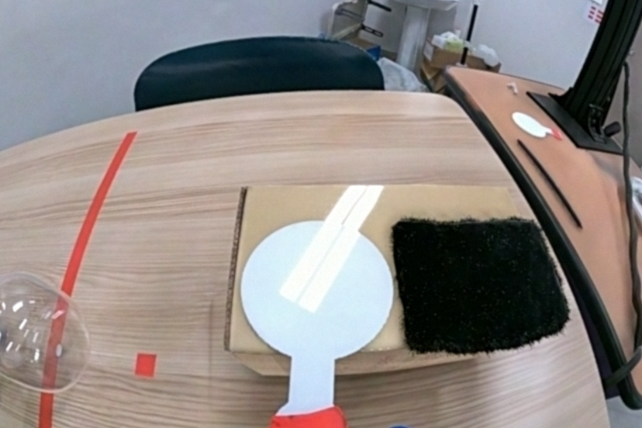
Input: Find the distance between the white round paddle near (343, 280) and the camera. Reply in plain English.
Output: 5.3 inches.
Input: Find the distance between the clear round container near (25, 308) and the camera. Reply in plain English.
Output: 5.1 inches.
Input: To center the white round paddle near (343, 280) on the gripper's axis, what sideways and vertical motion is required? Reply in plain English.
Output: The gripper should go 0.5 inches right and 1.7 inches up.
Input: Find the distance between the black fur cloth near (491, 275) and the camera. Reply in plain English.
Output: 5.2 inches.
